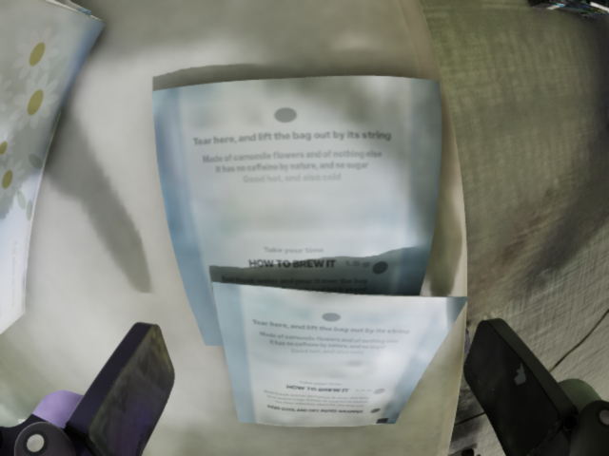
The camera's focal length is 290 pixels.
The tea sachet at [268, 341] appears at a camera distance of 7.9 cm.
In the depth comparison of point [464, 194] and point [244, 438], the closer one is point [244, 438].
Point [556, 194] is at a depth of 51.4 cm.
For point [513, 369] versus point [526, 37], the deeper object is point [526, 37].
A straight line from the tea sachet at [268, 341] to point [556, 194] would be 76.4 cm long.
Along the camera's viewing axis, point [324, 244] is 7.0 cm out.
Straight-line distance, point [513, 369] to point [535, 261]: 75.0 cm.
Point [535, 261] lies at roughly 57.2 cm from the camera.
